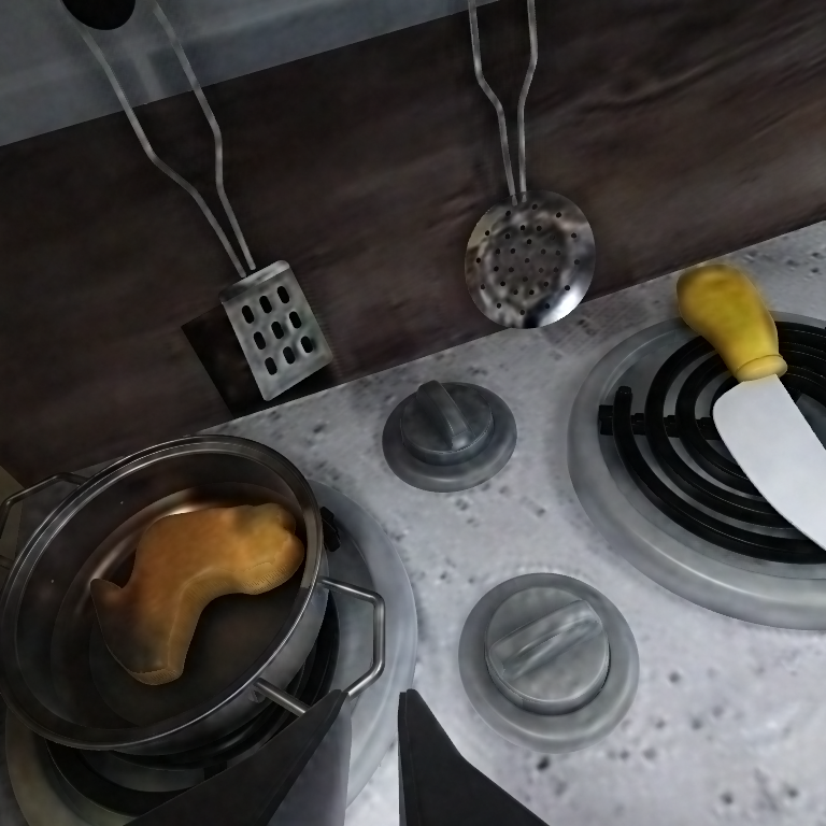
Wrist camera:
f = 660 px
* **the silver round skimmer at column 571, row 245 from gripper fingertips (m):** 0.201
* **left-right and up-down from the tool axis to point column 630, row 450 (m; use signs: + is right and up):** (0.081, -0.027)
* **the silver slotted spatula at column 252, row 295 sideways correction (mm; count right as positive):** -51
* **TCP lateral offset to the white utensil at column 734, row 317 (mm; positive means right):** 122
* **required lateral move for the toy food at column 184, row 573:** left
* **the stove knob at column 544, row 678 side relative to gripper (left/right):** right
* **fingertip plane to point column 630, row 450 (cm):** 11.9
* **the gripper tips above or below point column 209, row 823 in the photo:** above
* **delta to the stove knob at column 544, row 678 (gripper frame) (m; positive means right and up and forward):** (0.044, -0.063, 0.055)
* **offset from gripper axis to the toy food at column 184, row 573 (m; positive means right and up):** (-0.063, -0.045)
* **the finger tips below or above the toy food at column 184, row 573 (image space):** below
